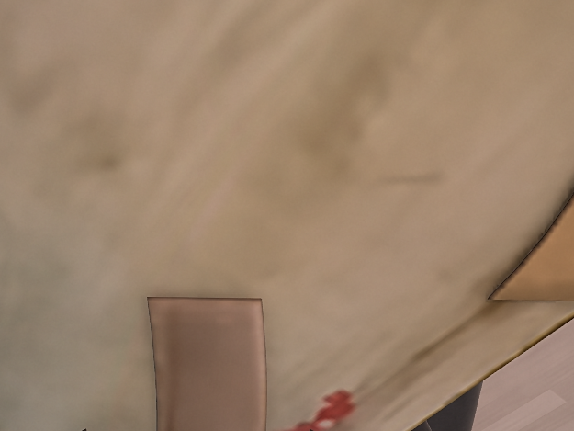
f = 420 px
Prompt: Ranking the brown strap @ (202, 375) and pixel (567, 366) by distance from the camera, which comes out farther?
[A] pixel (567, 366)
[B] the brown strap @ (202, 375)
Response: A

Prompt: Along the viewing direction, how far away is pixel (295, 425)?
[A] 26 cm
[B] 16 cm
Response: B

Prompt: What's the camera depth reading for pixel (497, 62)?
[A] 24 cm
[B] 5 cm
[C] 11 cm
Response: C

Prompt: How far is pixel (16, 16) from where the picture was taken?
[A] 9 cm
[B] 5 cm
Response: A

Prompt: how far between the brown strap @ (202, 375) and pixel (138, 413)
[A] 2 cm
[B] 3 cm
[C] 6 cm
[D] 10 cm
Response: B

